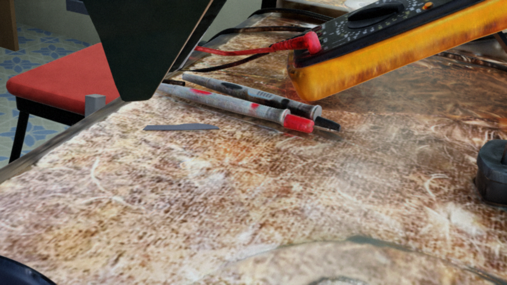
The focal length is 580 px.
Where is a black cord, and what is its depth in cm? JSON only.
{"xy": [301, 29], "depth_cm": 56.1}
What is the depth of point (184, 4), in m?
0.201
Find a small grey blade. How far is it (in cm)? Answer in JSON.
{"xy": [190, 125], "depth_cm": 37.6}
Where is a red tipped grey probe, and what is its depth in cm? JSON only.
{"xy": [243, 109], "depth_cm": 38.6}
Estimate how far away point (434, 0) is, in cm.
39.8
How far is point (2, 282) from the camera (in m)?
0.209
